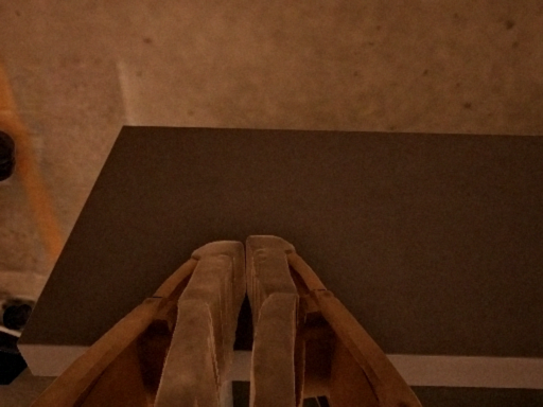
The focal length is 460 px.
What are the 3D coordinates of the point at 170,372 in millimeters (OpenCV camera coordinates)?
(-21, 34, 93)

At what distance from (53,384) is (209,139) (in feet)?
0.58

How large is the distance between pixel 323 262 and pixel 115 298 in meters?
0.08

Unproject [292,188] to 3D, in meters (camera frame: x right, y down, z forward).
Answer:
(0.010, -0.007, 0.220)

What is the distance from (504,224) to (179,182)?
0.490ft

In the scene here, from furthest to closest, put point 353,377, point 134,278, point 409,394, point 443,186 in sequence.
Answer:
point 443,186
point 134,278
point 353,377
point 409,394

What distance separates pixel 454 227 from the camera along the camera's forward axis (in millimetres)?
201

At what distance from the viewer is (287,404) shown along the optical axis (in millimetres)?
86

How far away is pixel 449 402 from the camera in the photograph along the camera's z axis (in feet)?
1.32

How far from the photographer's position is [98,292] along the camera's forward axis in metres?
0.17

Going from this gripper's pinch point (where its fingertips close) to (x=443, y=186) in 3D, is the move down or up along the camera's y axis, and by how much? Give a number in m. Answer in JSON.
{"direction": "up", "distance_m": 0.026}

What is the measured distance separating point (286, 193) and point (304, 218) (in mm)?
20

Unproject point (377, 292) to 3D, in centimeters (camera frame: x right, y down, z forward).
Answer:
(3.9, 3.3, 17.2)

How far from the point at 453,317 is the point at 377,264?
3.4 centimetres

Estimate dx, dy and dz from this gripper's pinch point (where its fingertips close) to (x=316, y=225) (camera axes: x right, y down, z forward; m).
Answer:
(0.029, -0.008, 0.027)

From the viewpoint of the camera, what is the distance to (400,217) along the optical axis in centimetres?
20.5

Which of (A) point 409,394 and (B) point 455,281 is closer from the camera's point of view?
(A) point 409,394

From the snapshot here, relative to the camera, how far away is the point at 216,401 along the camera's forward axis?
0.360ft

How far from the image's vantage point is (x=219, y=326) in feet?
0.43

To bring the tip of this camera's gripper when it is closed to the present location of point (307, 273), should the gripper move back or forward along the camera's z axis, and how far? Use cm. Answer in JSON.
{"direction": "back", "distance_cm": 3.7}

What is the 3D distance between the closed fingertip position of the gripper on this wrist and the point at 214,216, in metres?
0.04

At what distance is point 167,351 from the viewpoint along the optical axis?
11.5 cm

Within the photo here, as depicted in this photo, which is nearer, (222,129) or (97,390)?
(97,390)

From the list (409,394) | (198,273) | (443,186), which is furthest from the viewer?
(443,186)

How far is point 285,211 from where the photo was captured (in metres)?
0.21

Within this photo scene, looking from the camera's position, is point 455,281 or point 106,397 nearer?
point 106,397

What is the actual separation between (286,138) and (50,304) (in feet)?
0.48
